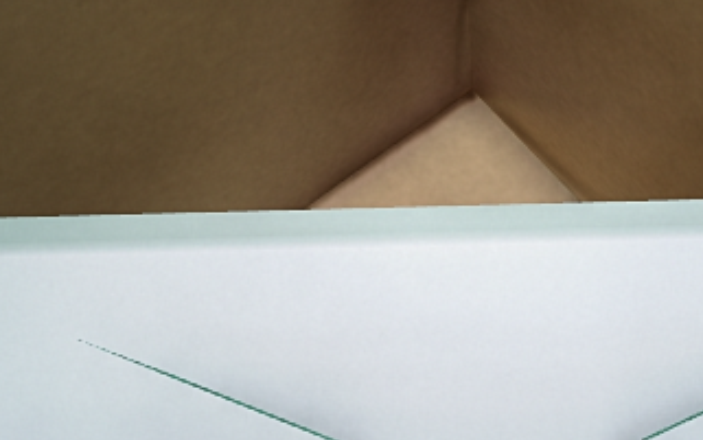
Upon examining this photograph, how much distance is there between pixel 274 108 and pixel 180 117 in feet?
0.17

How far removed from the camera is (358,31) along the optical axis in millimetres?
462

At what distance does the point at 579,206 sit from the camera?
0.06 meters

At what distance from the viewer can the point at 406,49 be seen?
0.49m

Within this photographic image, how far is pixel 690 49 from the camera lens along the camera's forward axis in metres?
0.36

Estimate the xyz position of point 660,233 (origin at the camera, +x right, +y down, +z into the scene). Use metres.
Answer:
(0.016, 0.001, 0.054)

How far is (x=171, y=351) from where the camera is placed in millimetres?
57

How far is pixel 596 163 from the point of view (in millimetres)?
479

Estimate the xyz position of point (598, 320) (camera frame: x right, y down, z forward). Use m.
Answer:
(0.013, 0.005, 0.054)

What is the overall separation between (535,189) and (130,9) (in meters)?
0.24

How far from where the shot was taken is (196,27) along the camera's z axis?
0.39 m

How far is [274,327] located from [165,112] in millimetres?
371

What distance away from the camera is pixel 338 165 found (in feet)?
1.74

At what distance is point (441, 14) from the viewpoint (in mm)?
492

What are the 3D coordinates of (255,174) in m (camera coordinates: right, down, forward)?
(-0.043, -0.021, 0.489)

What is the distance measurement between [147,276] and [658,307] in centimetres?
2.6
